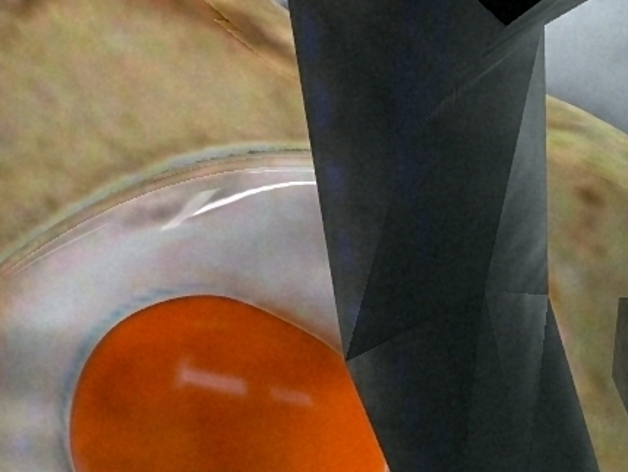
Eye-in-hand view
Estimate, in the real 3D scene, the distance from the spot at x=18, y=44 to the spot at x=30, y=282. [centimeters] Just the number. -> 2.8
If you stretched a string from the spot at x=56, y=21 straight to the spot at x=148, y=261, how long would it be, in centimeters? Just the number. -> 2.9
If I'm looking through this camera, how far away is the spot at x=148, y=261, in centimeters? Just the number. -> 15.7
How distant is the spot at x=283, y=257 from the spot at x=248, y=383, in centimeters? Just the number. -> 1.5
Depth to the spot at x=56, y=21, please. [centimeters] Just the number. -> 14.9
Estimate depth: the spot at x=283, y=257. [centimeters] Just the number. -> 15.8
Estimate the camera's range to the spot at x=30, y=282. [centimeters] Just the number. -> 16.0
